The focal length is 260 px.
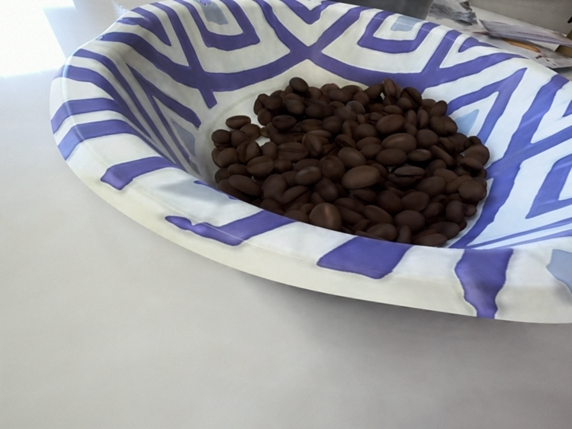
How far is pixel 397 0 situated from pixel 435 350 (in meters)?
0.186

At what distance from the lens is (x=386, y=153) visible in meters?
0.090

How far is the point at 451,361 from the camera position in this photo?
0.062 metres

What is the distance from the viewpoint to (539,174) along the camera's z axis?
0.075 metres

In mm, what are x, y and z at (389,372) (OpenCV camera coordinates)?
(23, 35, 59)

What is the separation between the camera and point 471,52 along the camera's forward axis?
0.353ft

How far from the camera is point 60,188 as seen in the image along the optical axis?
8.1 cm

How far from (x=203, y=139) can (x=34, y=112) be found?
0.070 metres

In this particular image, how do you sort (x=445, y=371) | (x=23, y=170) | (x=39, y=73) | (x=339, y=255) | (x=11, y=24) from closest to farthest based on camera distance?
(x=339, y=255)
(x=445, y=371)
(x=23, y=170)
(x=39, y=73)
(x=11, y=24)

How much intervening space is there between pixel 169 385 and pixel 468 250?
5.9cm

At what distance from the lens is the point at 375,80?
0.130m

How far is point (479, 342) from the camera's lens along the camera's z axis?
2.58 inches

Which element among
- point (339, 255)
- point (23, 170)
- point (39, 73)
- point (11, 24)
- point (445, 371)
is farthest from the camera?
point (11, 24)

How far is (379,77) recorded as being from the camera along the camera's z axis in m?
0.129

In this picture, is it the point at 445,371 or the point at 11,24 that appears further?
the point at 11,24

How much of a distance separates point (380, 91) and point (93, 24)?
18.6 centimetres

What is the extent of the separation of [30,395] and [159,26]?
101 millimetres

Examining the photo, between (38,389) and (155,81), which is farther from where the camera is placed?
(155,81)

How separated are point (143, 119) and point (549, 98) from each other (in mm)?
121

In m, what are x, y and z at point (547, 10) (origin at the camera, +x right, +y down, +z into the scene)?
(0.331, -0.258, 0.334)

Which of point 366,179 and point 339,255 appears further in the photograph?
point 366,179

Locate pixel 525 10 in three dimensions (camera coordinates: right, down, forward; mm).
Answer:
(316, -269, 349)

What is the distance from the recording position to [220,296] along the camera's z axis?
0.065m
